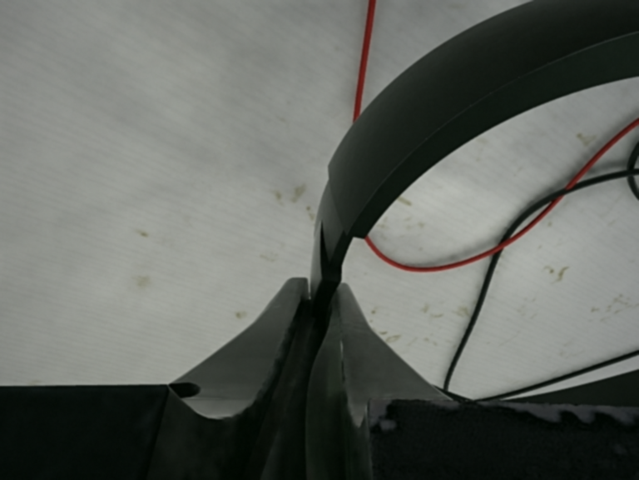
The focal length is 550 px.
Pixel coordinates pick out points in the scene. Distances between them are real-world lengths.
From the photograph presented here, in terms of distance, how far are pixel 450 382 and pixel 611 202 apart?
0.170 m

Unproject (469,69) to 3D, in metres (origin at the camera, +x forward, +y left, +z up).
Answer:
(0.096, -0.026, 0.030)

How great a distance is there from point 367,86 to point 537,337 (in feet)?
0.771

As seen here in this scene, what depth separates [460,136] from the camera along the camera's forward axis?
3.76 inches

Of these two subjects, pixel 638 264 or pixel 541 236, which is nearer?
pixel 541 236

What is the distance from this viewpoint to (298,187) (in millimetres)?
254

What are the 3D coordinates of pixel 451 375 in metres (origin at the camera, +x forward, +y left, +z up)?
(0.381, -0.092, -0.094)

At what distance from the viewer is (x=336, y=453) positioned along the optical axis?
0.229ft

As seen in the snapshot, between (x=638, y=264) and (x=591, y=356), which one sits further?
(x=591, y=356)

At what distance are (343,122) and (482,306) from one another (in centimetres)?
16.6

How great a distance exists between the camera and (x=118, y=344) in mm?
307

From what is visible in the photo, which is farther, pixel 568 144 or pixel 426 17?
pixel 568 144

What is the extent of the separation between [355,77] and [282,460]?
0.571ft

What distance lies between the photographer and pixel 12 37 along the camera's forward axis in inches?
7.50

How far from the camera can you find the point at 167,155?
232mm

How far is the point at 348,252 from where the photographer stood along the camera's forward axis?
289mm

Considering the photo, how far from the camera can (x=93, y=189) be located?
237mm
